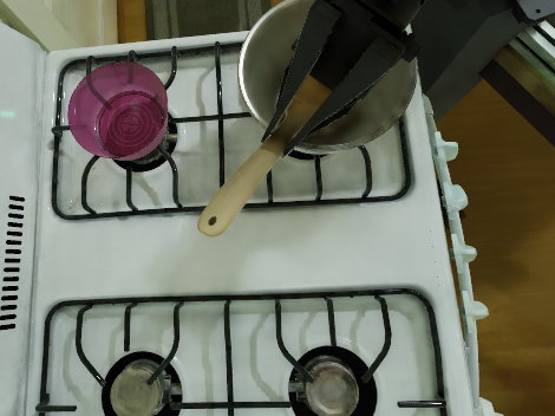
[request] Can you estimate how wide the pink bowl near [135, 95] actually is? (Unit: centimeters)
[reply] about 11.8 centimeters
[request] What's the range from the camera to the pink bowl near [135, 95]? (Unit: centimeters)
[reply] about 52.5 centimeters
